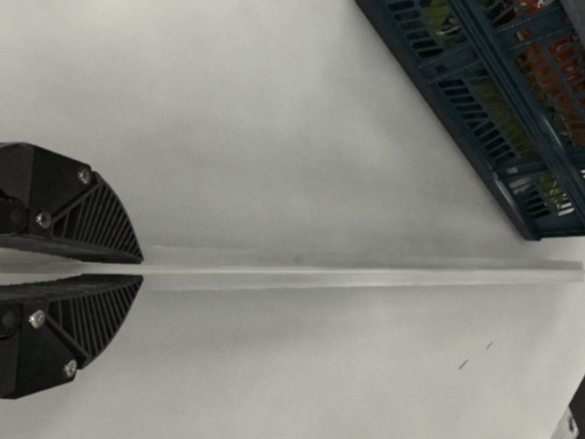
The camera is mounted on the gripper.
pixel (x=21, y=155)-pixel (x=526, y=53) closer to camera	pixel (x=21, y=155)
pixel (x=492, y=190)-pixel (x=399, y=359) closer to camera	pixel (x=399, y=359)
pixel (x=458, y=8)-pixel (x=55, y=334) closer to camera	pixel (x=55, y=334)
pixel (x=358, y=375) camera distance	12.8 inches
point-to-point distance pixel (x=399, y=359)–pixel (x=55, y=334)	10.7 inches
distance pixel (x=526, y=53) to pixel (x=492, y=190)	4.8 inches
